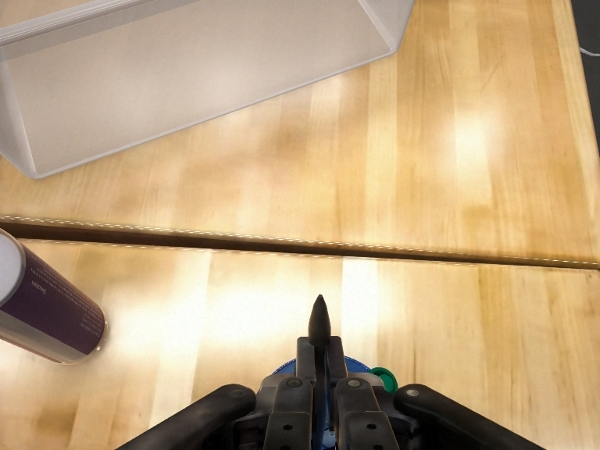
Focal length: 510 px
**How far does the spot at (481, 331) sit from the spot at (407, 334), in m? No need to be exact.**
Estimated: 0.06 m.

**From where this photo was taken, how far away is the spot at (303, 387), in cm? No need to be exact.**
17 cm from the camera.

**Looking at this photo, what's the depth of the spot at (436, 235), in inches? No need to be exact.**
It's roughly 16 in from the lens.

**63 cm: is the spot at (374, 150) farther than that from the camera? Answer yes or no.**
no

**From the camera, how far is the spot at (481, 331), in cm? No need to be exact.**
About 38 cm.

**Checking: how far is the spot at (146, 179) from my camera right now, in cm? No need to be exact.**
About 44 cm from the camera.

